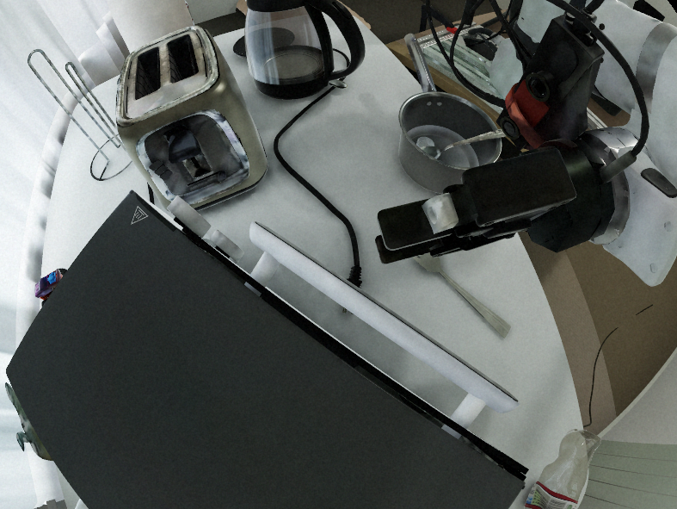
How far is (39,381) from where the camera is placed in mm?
141

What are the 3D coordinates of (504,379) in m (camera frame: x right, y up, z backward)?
(0.221, -0.158, -0.349)

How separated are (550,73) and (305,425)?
0.275 metres

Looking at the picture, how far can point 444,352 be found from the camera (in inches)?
6.22

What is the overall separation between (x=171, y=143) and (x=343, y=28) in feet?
1.014

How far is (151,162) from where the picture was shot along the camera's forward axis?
319mm

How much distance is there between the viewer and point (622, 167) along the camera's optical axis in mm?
131

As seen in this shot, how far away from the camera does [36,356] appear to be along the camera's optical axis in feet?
0.488

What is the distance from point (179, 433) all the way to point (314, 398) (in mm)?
82

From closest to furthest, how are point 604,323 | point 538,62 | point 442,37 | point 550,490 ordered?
point 538,62
point 550,490
point 442,37
point 604,323

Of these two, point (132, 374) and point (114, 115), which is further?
point (114, 115)

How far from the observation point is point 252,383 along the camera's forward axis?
0.156m

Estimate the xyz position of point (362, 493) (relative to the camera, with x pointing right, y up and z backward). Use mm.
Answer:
(17, -126, -134)

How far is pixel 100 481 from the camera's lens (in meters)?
0.121

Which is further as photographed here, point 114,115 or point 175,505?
point 114,115

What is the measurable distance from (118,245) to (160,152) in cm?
18.0

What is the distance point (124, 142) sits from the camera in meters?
0.284
